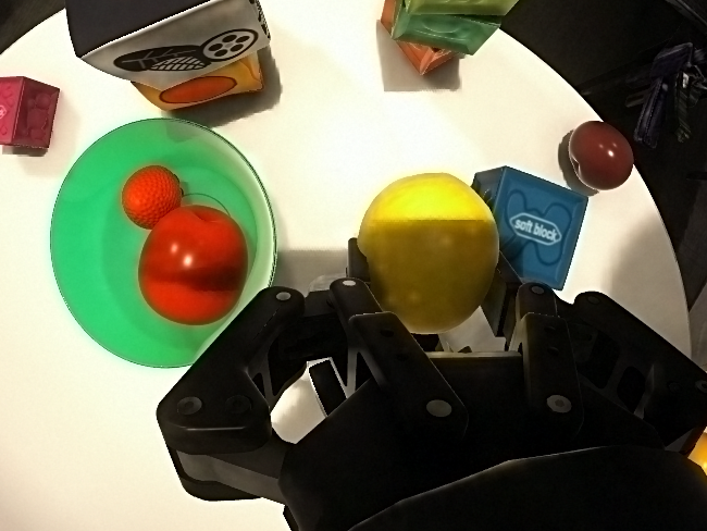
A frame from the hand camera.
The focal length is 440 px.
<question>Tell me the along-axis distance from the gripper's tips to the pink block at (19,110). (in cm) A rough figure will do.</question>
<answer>13</answer>
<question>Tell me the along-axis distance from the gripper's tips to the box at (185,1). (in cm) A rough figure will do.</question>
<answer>2</answer>
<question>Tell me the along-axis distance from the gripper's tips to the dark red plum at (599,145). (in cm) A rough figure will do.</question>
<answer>11</answer>
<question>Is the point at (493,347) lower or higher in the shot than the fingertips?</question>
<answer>lower</answer>
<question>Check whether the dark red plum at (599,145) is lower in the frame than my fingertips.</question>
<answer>no</answer>
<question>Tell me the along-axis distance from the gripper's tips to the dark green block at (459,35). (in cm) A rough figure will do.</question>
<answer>11</answer>
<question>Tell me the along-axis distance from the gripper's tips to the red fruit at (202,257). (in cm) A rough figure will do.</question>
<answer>7</answer>
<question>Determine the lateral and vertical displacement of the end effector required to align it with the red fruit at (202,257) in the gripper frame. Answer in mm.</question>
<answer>114 left, 30 down</answer>
